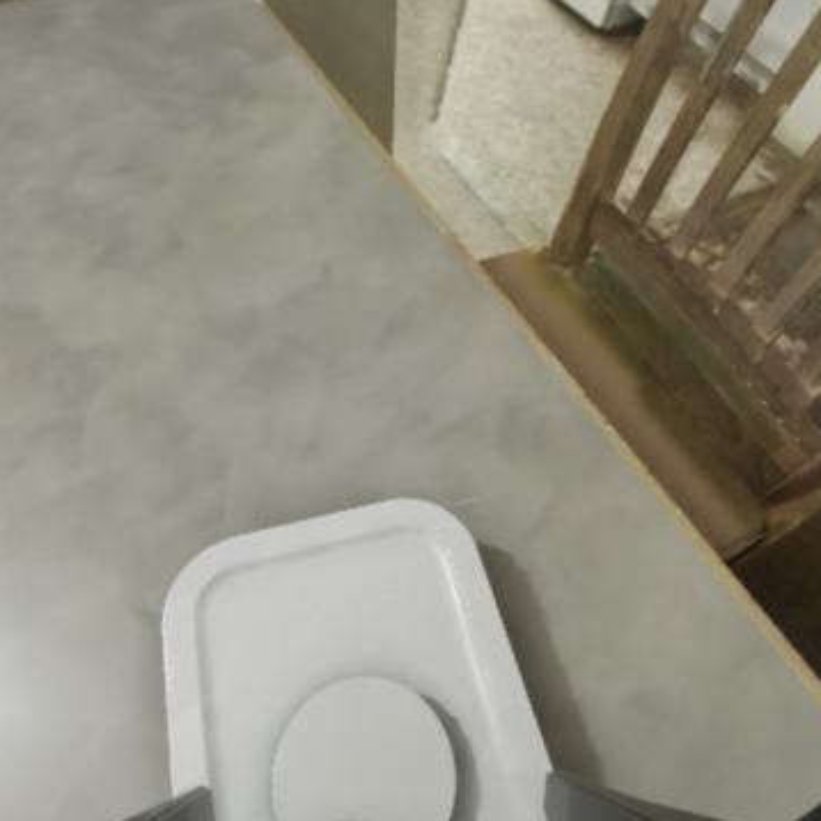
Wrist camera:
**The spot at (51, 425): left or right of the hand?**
Left

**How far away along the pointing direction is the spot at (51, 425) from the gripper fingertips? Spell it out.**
Sixteen centimetres

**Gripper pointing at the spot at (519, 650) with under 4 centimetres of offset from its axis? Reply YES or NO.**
NO

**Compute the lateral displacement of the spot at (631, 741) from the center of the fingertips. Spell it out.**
Nine centimetres to the right

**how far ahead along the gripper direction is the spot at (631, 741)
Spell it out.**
Six centimetres

